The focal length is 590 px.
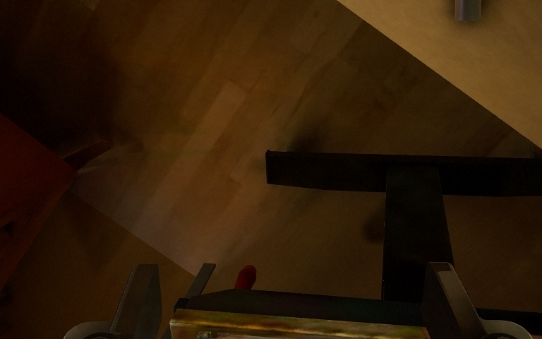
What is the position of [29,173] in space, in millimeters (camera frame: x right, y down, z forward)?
(-483, 8, 1181)

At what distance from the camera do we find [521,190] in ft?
3.863

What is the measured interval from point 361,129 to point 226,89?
1.073ft

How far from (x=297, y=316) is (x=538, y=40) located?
0.416 metres

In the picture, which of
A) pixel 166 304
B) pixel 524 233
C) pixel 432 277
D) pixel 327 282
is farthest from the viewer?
pixel 166 304

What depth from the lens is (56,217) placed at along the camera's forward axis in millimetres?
1612

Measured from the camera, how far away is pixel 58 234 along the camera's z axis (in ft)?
5.352

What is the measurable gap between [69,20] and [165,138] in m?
0.355

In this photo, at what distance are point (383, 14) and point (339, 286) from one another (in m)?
1.082

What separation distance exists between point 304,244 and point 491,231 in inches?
17.65

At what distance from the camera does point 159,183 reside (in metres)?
1.508

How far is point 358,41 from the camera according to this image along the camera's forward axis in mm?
1282

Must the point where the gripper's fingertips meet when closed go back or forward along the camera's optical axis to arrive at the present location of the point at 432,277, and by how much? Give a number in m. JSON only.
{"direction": "back", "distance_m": 0.021}

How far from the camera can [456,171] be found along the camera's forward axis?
118.2cm

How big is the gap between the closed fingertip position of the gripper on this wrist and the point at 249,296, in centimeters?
58.8

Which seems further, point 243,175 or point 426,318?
point 243,175

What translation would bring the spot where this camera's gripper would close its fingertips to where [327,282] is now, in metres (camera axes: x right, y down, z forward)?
(0.137, 0.259, 1.317)

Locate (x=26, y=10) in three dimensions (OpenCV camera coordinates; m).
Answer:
(-0.583, -0.379, 1.405)

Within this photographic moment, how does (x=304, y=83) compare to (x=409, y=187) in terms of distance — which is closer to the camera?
(x=409, y=187)

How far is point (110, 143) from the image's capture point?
149.4 centimetres

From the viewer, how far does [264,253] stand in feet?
5.004

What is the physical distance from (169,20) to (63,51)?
286mm

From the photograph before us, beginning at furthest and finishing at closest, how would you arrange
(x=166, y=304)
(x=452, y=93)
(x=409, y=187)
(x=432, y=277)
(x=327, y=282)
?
(x=166, y=304)
(x=327, y=282)
(x=452, y=93)
(x=409, y=187)
(x=432, y=277)

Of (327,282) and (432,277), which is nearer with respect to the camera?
(432,277)

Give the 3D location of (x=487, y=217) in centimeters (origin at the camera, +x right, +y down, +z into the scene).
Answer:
(50.3, 11.3, 137.2)

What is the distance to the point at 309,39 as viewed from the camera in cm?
130.1

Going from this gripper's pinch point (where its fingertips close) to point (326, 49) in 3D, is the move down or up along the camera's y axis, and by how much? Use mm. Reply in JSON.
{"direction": "up", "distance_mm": 299}
